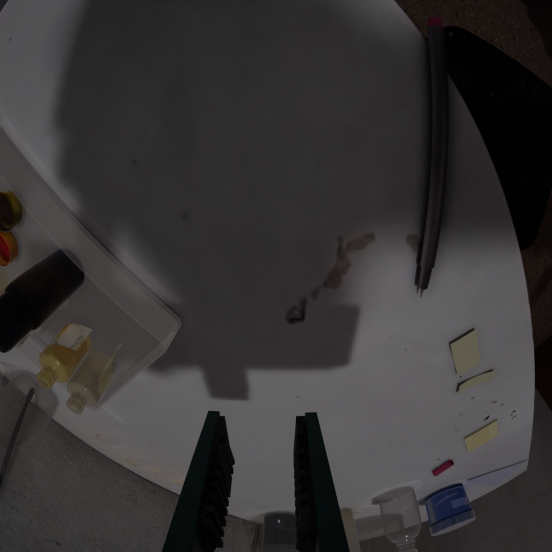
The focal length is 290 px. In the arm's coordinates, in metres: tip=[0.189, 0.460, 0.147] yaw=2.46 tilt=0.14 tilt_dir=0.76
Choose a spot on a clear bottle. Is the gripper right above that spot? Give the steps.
Clear bottle: pixel (402, 500)
Spot straight below the gripper: (269, 319)
Error right in the picture ~ 0.175 m
Error up in the picture ~ -0.303 m
Picture right, in the arm's axes = (cos(yaw), sin(yaw)) = (cos(2.46), sin(2.46)) = (-0.777, 0.630)
Picture up, in the arm's axes = (-sin(yaw), cos(yaw)) = (-0.630, -0.777)
Move = error right * picture right + error up * picture up = 0.175 * (-0.777, 0.630) + (-0.303) * (-0.630, -0.777) = (0.055, 0.346) m
Goal = tip + move = (0.189, 0.460) + (0.055, 0.346) = (0.244, 0.806) m
Distance to move = sqrt(0.055**2 + 0.346**2) = 0.350 m
Lined up (within 0.02 m)? 0.350 >= 0.02, so no
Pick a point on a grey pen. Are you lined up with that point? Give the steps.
Grey pen: pixel (438, 157)
Spot straight below the gripper: (269, 319)
Error right in the picture ~ 0.079 m
Error up in the picture ~ 0.094 m
Picture right, in the arm's axes = (cos(yaw), sin(yaw)) = (cos(2.46), sin(2.46)) = (-0.777, 0.630)
Picture up, in the arm's axes = (-sin(yaw), cos(yaw)) = (-0.630, -0.777)
Move = error right * picture right + error up * picture up = 0.079 * (-0.777, 0.630) + 0.094 * (-0.630, -0.777) = (-0.121, -0.023) m
Goal = tip + move = (0.189, 0.460) + (-0.121, -0.023) = (0.068, 0.437) m
Distance to move = sqrt((-0.121)**2 + (-0.023)**2) = 0.123 m
Lined up (within 0.02 m)? 0.123 >= 0.02, so no
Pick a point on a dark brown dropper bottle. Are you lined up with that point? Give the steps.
Dark brown dropper bottle: pixel (58, 268)
Spot straight below the gripper: (269, 319)
Error right in the picture ~ -0.116 m
Error up in the picture ~ 0.043 m
Picture right, in the arm's axes = (cos(yaw), sin(yaw)) = (cos(2.46), sin(2.46)) = (-0.777, 0.630)
Picture up, in the arm's axes = (-sin(yaw), cos(yaw)) = (-0.630, -0.777)
Move = error right * picture right + error up * picture up = -0.116 * (-0.777, 0.630) + 0.043 * (-0.630, -0.777) = (0.063, -0.106) m
Goal = tip + move = (0.189, 0.460) + (0.063, -0.106) = (0.252, 0.354) m
Distance to move = sqrt(0.063**2 + (-0.106)**2) = 0.123 m
Lined up (within 0.02 m)? 0.123 >= 0.02, so no
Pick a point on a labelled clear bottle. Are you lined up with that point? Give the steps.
Labelled clear bottle: pixel (88, 379)
Spot straight below the gripper: (269, 319)
Error right in the picture ~ -0.121 m
Error up in the picture ~ -0.035 m
Picture right, in the arm's axes = (cos(yaw), sin(yaw)) = (cos(2.46), sin(2.46)) = (-0.777, 0.630)
Picture up, in the arm's axes = (-sin(yaw), cos(yaw)) = (-0.630, -0.777)
Move = error right * picture right + error up * picture up = -0.121 * (-0.777, 0.630) + (-0.035) * (-0.630, -0.777) = (0.116, -0.049) m
Goal = tip + move = (0.189, 0.460) + (0.116, -0.049) = (0.305, 0.411) m
Distance to move = sqrt(0.116**2 + (-0.049)**2) = 0.126 m
Lined up (within 0.02 m)? 0.126 >= 0.02, so no
